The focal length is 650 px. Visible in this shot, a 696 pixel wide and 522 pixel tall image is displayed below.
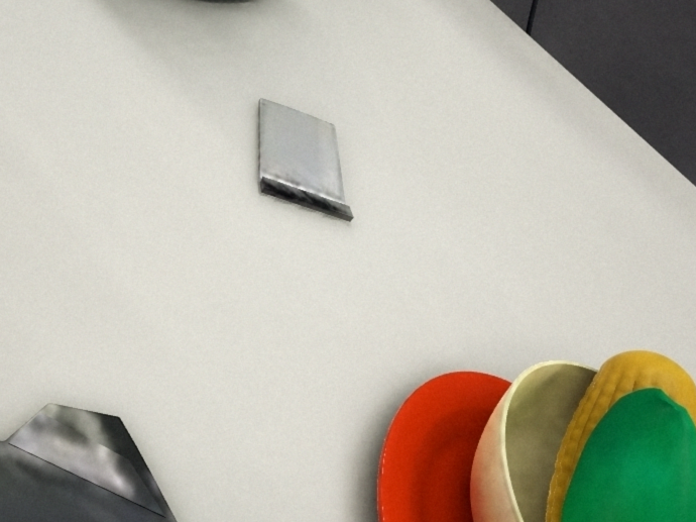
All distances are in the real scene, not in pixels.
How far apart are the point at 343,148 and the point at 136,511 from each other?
170 mm

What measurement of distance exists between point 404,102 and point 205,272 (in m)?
0.166

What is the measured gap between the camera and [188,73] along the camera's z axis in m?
0.249

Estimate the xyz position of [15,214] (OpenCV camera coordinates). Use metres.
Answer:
(-0.093, -0.013, 0.175)

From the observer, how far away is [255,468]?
17.0cm

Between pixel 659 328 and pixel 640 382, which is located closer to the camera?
pixel 640 382

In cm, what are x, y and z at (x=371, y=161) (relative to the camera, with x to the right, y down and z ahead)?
(1.0, -4.3, 27.8)

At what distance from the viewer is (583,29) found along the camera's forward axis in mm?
943

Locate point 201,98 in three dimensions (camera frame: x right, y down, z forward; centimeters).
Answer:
(-5.7, -6.3, 24.5)

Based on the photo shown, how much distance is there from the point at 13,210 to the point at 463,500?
15.3cm

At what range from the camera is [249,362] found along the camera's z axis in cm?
18.8

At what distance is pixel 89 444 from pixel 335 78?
20.8cm

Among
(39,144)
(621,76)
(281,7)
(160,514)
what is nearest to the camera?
(160,514)

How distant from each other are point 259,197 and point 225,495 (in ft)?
0.344

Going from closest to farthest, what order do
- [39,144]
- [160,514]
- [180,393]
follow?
[160,514], [180,393], [39,144]

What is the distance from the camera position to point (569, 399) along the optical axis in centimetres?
21.2

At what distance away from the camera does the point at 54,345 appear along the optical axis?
0.525ft

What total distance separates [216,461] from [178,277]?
55 millimetres

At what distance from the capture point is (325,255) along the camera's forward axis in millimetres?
230

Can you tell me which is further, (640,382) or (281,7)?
(281,7)

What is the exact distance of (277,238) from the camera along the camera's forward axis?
0.730 feet

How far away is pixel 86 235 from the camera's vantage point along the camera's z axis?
0.600 feet

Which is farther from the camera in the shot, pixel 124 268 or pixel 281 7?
pixel 281 7
